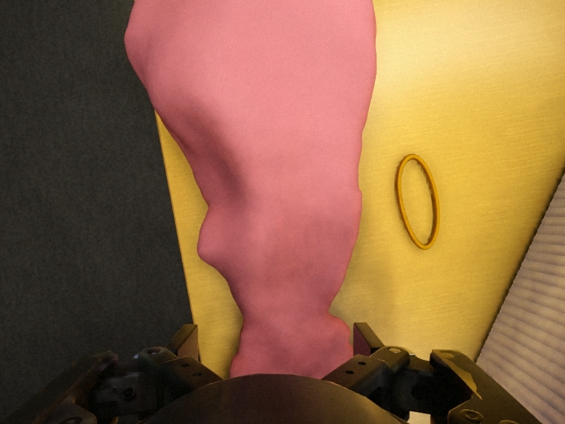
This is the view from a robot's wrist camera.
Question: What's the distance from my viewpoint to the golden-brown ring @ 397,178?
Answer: 23.9 centimeters

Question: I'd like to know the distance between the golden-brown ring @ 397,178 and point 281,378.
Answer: 19.6 centimeters

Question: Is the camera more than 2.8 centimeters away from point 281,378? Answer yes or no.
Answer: yes

